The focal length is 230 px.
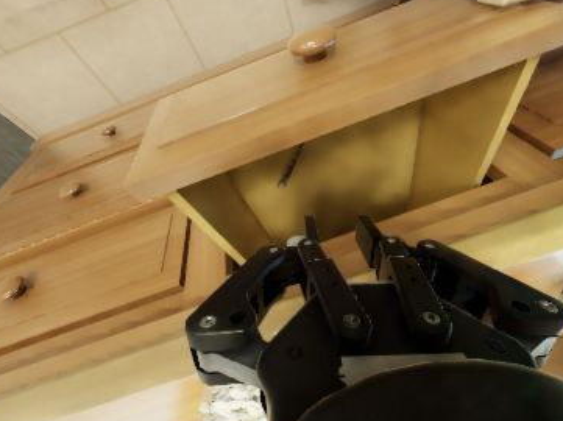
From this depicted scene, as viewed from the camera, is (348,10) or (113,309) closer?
(113,309)

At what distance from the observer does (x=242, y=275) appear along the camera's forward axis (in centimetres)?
10.3

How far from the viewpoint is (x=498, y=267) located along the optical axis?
155 mm

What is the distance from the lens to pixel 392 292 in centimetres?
8.9

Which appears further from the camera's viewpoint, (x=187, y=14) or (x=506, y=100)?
(x=187, y=14)

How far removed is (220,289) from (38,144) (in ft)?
3.587

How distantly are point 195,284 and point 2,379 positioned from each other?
20.2 centimetres

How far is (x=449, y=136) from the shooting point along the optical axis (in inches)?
10.74

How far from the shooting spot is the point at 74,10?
70.5 centimetres

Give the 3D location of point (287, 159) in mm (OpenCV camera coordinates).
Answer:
(16, -74, 344)

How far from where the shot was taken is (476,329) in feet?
0.229

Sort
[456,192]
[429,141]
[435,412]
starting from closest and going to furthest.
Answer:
[435,412]
[456,192]
[429,141]

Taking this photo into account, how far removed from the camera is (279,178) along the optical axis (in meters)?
0.367

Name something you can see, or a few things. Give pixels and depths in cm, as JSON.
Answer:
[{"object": "drawer", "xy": [63, 286], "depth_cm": 35.7}]

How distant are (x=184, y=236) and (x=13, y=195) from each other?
2.023 feet

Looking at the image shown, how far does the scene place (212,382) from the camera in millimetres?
85

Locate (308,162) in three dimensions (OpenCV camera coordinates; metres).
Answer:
(0.047, -0.072, 0.353)

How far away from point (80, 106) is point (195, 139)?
96.2cm
